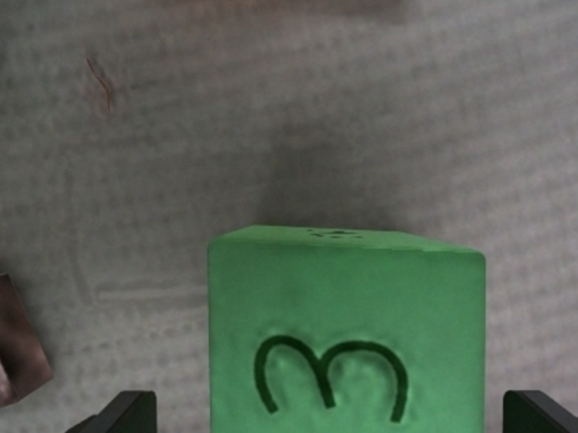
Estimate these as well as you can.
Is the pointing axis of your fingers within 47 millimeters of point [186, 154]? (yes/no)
No

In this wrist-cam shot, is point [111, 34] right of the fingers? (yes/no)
No

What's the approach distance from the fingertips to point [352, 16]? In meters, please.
0.066 meters along the approach axis.

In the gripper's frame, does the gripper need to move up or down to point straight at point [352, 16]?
It's up in the gripper's frame.

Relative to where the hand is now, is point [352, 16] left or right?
Right, judging by the image.

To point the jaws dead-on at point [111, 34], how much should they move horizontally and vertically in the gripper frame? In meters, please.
The gripper should go 0.093 meters left and 0.133 meters up.

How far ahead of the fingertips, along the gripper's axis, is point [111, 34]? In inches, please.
2.6 inches forward.

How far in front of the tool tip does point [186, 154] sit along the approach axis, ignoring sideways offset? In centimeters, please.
Point [186, 154]: 6.6 centimeters.

